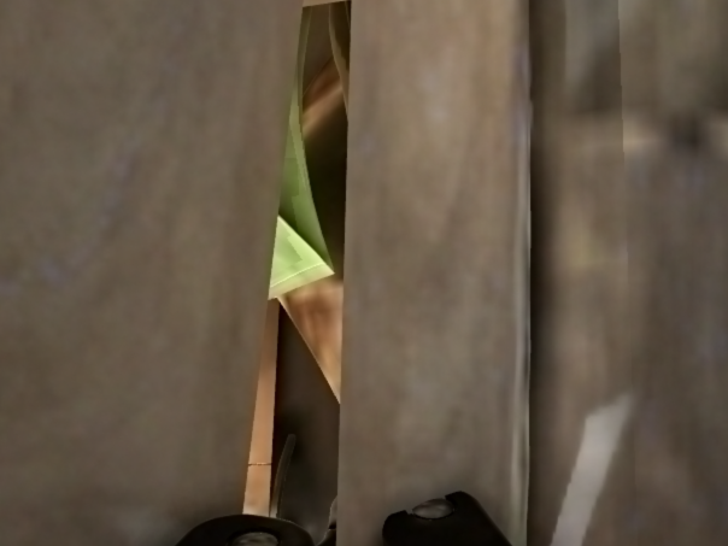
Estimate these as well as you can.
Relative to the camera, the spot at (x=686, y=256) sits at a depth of 13.1 cm.
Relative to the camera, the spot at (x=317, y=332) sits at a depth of 46.7 cm.
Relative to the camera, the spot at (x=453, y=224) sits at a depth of 13.2 cm.
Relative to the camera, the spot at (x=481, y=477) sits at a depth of 12.7 cm.
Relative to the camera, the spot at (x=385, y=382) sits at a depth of 12.4 cm.
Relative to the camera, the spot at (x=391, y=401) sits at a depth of 12.4 cm.
